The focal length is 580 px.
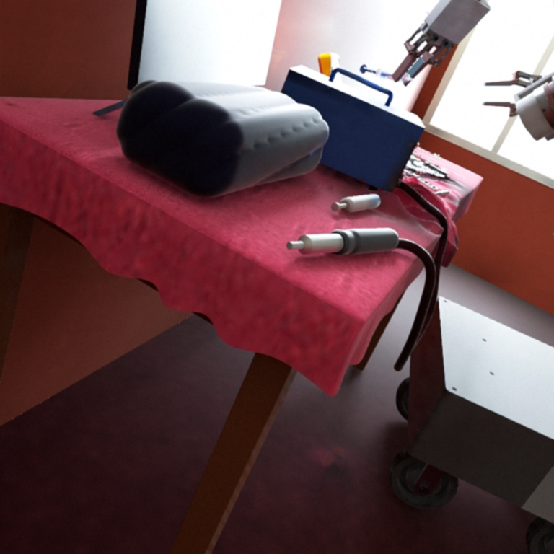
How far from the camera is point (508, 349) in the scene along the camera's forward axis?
1591mm

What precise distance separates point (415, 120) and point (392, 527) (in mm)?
964

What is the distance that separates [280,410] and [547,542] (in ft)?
2.437

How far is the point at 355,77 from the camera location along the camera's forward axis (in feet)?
3.332

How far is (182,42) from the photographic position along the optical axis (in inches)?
31.26

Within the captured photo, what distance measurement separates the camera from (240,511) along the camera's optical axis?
4.167ft

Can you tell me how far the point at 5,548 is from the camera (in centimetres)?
100.7

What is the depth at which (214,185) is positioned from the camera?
63.4cm

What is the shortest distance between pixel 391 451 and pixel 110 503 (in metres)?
0.833

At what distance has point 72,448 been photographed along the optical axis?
4.105 ft

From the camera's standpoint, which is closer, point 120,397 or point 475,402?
point 475,402

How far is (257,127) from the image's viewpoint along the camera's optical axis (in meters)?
0.665

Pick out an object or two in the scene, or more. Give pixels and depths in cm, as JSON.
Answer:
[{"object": "dark padded case", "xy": [224, 133], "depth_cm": 61.2}, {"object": "white solder pump", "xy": [365, 203], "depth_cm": 86.3}, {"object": "dark hose", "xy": [423, 311], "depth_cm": 80.5}, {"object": "hot air gun", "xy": [357, 243], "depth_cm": 66.6}]

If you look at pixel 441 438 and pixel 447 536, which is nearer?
pixel 441 438

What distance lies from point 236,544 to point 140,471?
26.1 centimetres

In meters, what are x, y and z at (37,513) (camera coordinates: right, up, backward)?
(-0.450, -0.446, -1.087)

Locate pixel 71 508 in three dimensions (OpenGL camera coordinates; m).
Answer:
(-0.399, -0.451, -1.122)

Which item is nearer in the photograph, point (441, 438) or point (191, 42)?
point (191, 42)
